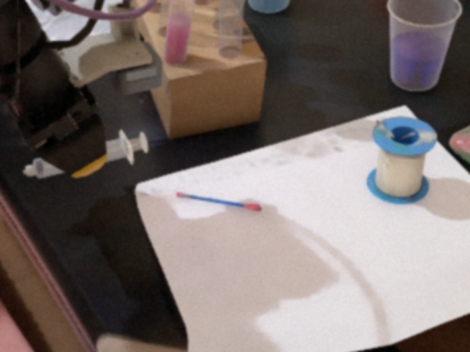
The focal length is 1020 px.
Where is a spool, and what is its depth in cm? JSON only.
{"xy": [407, 168], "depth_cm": 88.8}
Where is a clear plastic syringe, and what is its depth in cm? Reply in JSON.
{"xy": [123, 146], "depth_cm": 90.9}
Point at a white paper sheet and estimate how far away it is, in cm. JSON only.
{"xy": [271, 268], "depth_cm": 86.0}
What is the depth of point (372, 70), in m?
1.065
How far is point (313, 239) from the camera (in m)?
0.882
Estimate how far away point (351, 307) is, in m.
0.820
